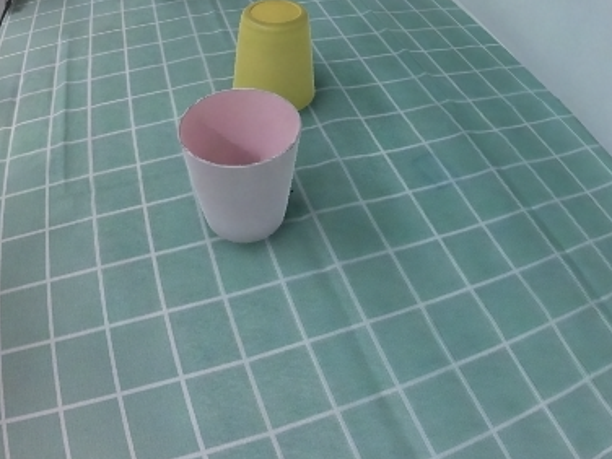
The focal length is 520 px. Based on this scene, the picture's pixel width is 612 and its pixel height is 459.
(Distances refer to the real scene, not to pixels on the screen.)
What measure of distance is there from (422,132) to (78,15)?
0.443 meters

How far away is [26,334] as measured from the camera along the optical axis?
1.000 ft

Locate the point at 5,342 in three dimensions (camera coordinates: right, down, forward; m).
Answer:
(-0.197, 0.073, 0.300)

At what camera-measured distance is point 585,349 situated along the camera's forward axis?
0.307 metres

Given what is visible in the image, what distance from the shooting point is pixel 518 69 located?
525mm

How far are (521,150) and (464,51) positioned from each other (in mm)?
171

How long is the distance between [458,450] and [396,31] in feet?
1.494

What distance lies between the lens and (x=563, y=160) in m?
0.429

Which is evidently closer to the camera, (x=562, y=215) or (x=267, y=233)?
(x=267, y=233)

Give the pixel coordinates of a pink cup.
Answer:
(246, 140)

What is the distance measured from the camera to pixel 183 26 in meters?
0.548

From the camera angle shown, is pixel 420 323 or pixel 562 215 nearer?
pixel 420 323

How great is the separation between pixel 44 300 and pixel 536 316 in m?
0.329

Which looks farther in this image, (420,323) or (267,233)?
(267,233)

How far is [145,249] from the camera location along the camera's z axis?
35.2 centimetres

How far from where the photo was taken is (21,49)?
521 mm

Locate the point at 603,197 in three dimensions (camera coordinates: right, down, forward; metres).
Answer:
(0.254, -0.026, 0.400)

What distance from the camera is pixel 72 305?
12.64 inches
